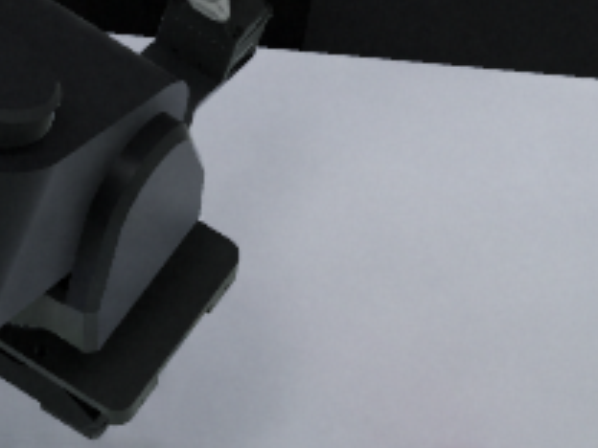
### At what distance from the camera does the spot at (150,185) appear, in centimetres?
About 60.6 centimeters.

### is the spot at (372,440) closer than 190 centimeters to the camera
Yes.

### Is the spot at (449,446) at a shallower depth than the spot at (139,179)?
No.

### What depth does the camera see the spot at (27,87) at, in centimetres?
About 55.2 centimeters.

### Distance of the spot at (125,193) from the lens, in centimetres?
About 59.8 centimeters.

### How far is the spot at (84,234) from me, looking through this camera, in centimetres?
About 60.8 centimeters.

